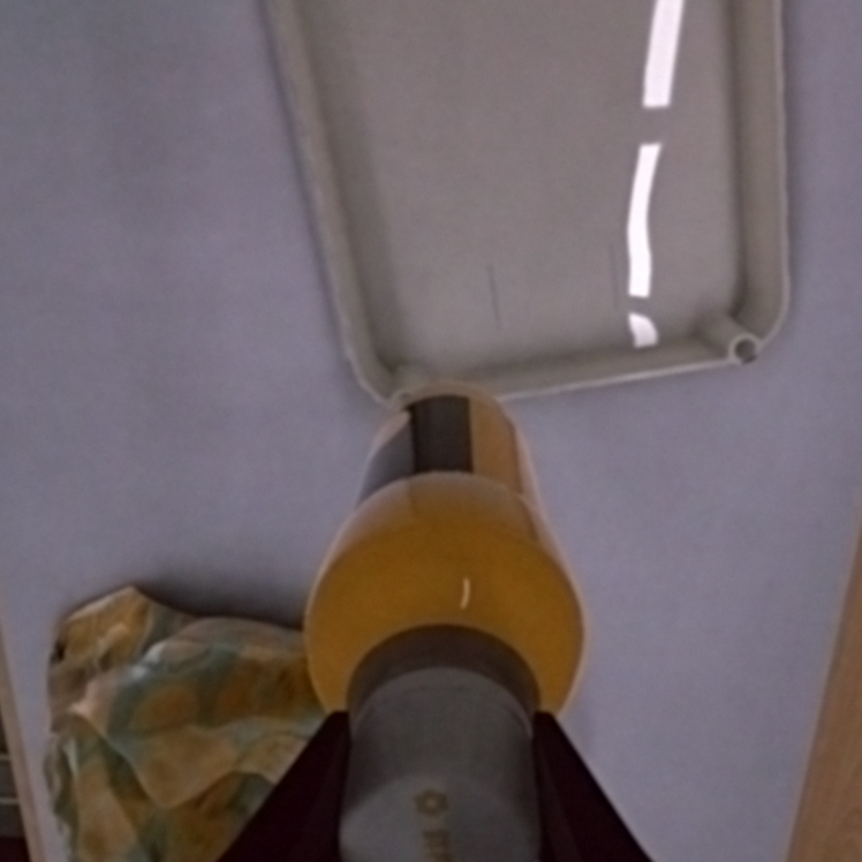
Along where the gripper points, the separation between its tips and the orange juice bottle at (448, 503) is 33 mm.
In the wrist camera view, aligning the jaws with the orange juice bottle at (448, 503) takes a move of 1 mm to the right and 25 mm up.
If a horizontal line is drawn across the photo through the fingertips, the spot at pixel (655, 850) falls below it.
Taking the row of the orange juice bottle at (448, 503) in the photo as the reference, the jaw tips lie below it.
